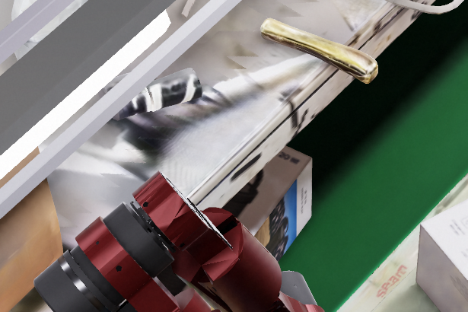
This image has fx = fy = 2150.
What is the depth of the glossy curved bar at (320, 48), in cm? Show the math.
Physical size ≈ 13.7 cm
Opposite edges: (262, 23), (377, 73)
Size in the image = √((377 − 262)² + (73 − 23)²) = 125 px
Depth = focal length × physical size ÷ size in the image = 2150 × 13.7 ÷ 125 = 235.6 cm
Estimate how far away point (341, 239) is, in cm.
273.0
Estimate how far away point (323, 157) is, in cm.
281.7
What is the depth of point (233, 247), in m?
1.851
